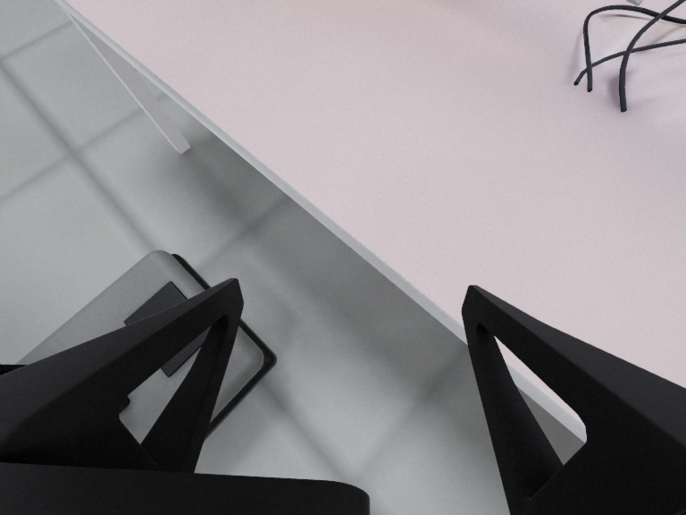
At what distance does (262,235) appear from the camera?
1.057 meters

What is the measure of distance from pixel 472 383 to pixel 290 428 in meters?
0.545

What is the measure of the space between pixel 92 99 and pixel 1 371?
132.7 centimetres

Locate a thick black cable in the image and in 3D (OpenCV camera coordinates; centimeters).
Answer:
(621, 76), at (25.3, -16.4, 26.8)

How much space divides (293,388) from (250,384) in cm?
14.0

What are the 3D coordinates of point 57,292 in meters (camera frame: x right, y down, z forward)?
(-0.971, 0.120, 1.003)

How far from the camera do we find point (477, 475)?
78.9 cm

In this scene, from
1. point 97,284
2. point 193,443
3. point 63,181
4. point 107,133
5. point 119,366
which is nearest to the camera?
point 119,366

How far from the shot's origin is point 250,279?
100.0 cm

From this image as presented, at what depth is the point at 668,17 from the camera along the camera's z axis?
0.306 metres

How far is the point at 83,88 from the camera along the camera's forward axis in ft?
4.416

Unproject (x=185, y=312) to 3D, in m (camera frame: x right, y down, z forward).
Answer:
(-0.044, 0.015, 0.082)

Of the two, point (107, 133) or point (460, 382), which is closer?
point (460, 382)

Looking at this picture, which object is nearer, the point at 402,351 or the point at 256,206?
the point at 402,351

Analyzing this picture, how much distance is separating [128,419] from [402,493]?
0.707m

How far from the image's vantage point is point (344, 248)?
40.59 inches

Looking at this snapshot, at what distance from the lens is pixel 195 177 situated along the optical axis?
3.787 ft

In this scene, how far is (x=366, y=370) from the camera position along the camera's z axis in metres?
0.888
